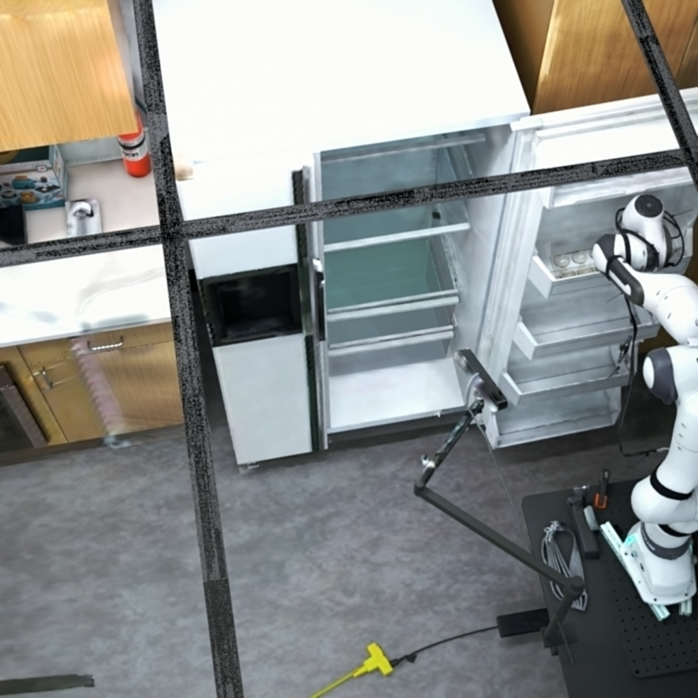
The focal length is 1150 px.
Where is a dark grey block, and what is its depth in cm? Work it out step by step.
Pixel: (590, 523)
Edge pixels: (577, 496), (596, 556)
Size in pixels = √((596 - 577)² + (556 - 496)²) = 63 px
Actual size ≈ 16.0 cm
Distance = focal length × actual size / size in pixels = 1150 × 16.0 / 63 = 292.1 cm
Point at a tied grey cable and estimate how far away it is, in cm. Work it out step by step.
Pixel: (574, 568)
Edge pixels: (542, 558), (578, 550)
Size in pixels = √((578 - 542)² + (558 - 550)²) = 37 px
Actual size ≈ 9.7 cm
Distance = focal length × actual size / size in pixels = 1150 × 9.7 / 37 = 301.5 cm
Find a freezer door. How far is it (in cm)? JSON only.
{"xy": [254, 268], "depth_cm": 295.9}
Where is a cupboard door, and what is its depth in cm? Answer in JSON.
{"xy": [94, 399], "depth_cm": 380.3}
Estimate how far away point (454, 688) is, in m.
3.737
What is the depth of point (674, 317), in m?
2.479
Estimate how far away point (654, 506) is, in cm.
257.9
